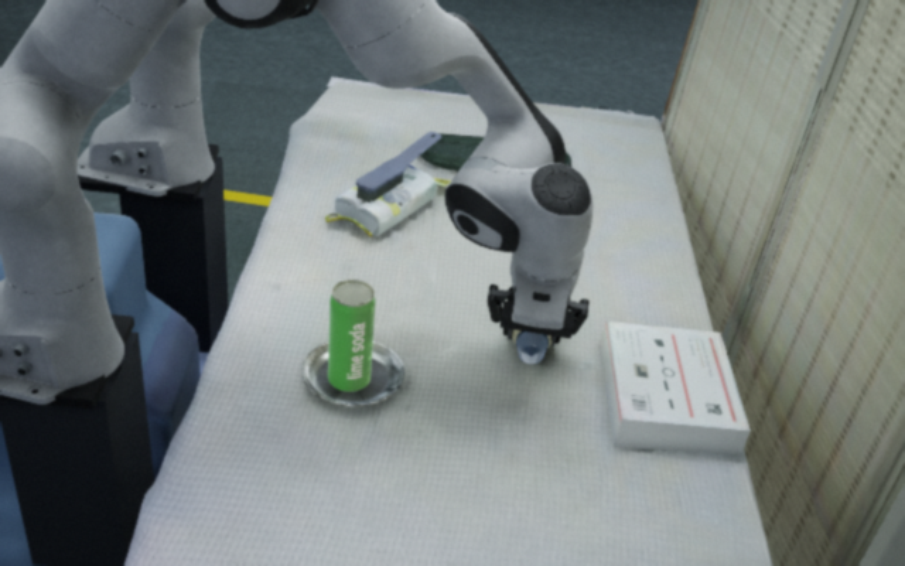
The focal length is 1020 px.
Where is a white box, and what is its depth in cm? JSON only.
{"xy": [656, 364], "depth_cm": 137.0}
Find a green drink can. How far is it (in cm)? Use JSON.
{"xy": [352, 347], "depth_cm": 128.0}
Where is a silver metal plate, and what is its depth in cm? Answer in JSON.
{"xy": [390, 379], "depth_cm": 135.7}
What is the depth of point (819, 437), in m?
1.483
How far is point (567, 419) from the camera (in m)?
1.330
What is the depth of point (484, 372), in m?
1.392
